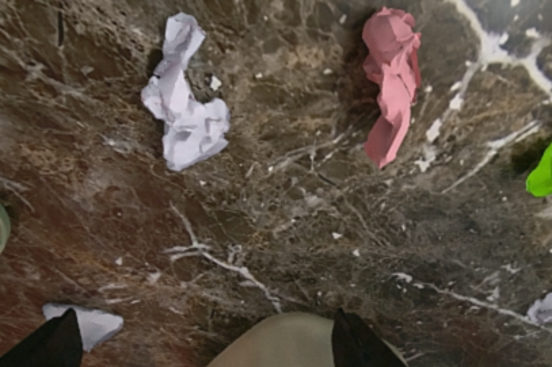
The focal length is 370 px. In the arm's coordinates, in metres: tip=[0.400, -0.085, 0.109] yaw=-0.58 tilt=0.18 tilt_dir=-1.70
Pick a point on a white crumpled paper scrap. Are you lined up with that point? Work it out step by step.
White crumpled paper scrap: at (171, 98)
Spot straight below the gripper: (209, 134)
Gap right in the picture ≈ -0.016 m
Gap up in the picture ≈ 0.026 m
Picture right, in the arm's axes = (cos(yaw), sin(yaw)) = (cos(-0.58), sin(-0.58)) = (0.836, -0.548)
Picture up, in the arm's axes = (-sin(yaw), cos(yaw)) = (0.548, 0.836)
Move = gap right × picture right + gap up × picture up = -0.016 × (0.836, -0.548) + 0.026 × (0.548, 0.836) = (0.001, 0.031) m
New position = tip + move = (0.400, -0.085) + (0.001, 0.031) = (0.401, -0.054) m
Length of the move = √(0.001² + 0.031²) = 0.031 m
Lined up (within 0.02 m)? 0.031 ≥ 0.02, so no
